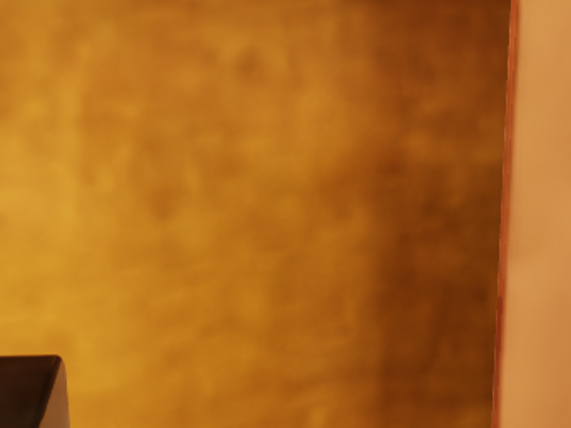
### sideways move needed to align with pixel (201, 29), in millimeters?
20 mm to the left

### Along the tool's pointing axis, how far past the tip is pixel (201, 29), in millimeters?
About 76 mm

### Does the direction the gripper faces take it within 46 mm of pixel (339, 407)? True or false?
False

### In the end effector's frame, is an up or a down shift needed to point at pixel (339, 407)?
Down

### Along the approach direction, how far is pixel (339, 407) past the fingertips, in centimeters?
About 8.8 cm

